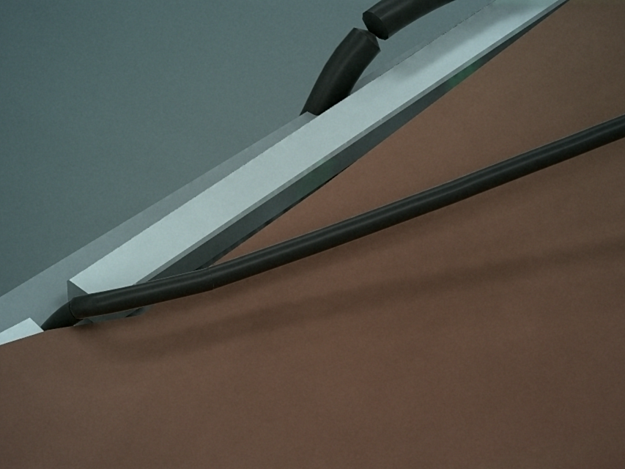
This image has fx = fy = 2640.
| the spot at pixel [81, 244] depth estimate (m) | 1.864 |
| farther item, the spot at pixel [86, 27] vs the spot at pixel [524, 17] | spot at pixel [86, 27] |
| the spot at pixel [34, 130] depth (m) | 1.955 |
